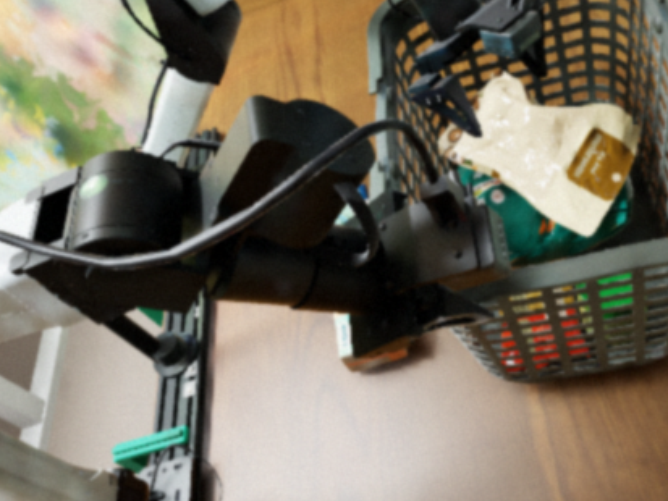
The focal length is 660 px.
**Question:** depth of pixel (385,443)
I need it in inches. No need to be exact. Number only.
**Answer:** 29

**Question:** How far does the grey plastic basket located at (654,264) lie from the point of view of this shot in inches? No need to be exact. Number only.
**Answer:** 17

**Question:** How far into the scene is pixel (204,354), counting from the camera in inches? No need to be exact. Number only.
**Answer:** 36

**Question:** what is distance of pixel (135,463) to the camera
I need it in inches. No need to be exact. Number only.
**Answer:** 34

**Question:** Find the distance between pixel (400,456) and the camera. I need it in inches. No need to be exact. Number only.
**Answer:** 29

